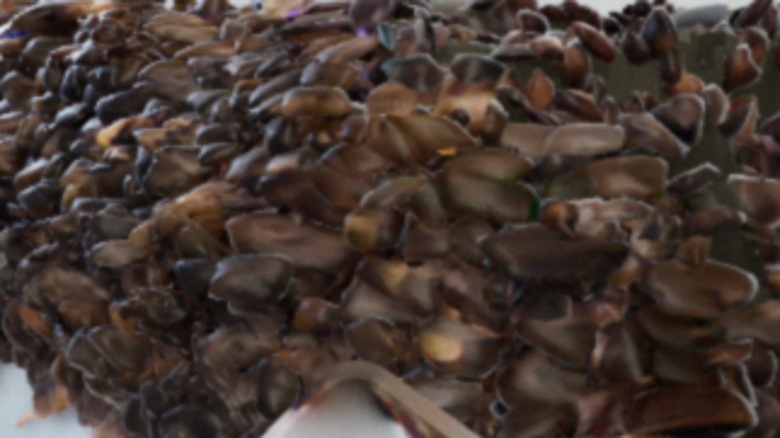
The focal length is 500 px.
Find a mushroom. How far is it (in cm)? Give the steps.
Position in the image: (420, 221)
Opposite edges: (363, 249), (440, 203)
Span in pixels = √((440 - 363)² + (249 - 203)²) = 90 px
Physical span ≈ 6.1 cm
Distance = focal length × physical span / span in pixels = 500 × 6.1 / 90 = 33.9 cm
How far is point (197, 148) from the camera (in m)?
0.37
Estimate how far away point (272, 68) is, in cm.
39.2
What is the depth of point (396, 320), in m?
0.33
